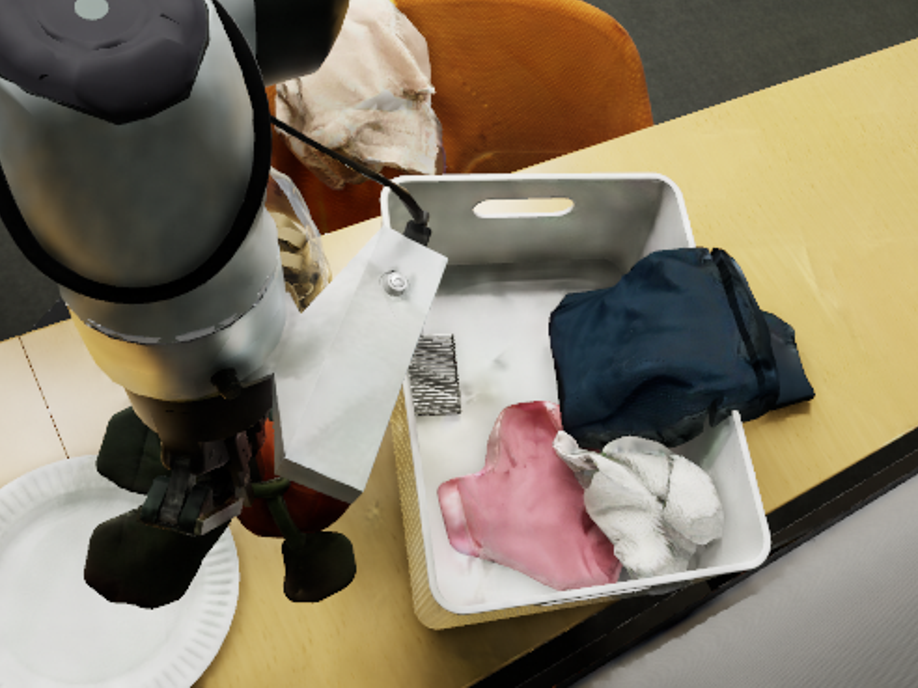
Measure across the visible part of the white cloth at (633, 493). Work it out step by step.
True size ≈ 10.1 cm
Endpoints: (593, 520), (686, 460)
Size in pixels = √((686 - 593)² + (520 - 460)²) = 111 px
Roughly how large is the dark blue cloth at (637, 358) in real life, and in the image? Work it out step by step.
True size ≈ 21.3 cm
Endpoints: (556, 387), (768, 313)
Size in pixels = √((768 - 556)² + (387 - 313)²) = 225 px
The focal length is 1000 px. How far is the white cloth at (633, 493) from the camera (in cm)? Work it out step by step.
Distance from the camera = focal length × true size / size in pixels = 1000 × 10.1 / 111 = 91.0 cm
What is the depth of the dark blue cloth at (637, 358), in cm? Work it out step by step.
Distance from the camera = focal length × true size / size in pixels = 1000 × 21.3 / 225 = 94.7 cm
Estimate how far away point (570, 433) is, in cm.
94.8
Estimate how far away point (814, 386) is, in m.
1.109
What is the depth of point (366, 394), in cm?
45.0
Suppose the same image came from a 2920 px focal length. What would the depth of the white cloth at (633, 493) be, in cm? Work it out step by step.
Distance from the camera = focal length × true size / size in pixels = 2920 × 10.1 / 111 = 265.7 cm
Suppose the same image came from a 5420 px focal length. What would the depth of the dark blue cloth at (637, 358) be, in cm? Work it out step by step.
Distance from the camera = focal length × true size / size in pixels = 5420 × 21.3 / 225 = 513.1 cm
